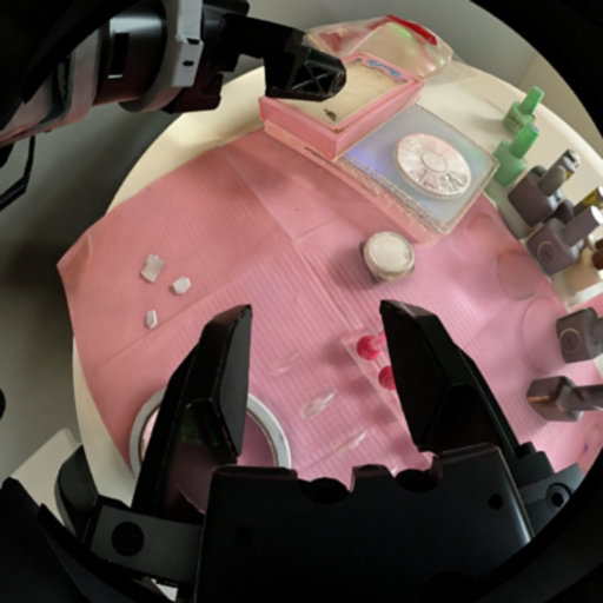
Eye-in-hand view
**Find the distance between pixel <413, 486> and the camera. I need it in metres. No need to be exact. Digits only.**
0.03

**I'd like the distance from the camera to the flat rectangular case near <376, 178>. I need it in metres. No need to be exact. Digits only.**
0.18

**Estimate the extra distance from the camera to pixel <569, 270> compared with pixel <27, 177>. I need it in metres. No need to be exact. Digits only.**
0.10

